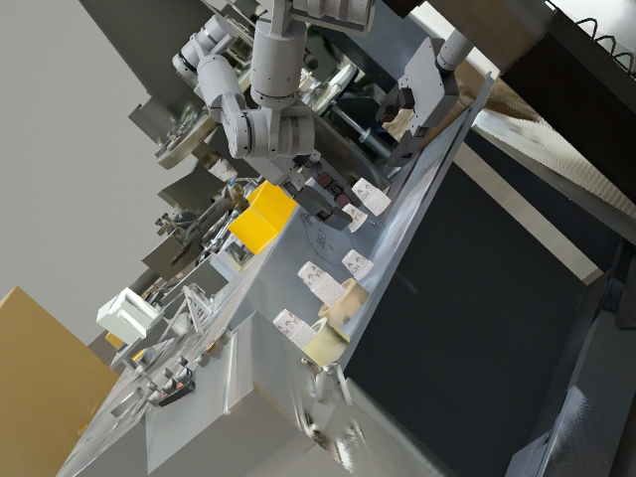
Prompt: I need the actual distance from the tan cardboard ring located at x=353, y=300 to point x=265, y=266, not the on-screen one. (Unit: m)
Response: 0.20

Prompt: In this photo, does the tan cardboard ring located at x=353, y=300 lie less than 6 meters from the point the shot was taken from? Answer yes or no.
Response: Yes

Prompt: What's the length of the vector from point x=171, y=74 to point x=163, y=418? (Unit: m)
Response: 1.19

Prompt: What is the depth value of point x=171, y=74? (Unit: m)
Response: 5.10

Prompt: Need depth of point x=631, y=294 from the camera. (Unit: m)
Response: 4.45

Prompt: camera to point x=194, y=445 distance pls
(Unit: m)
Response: 4.06

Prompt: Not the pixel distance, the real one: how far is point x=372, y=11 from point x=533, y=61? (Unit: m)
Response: 0.47

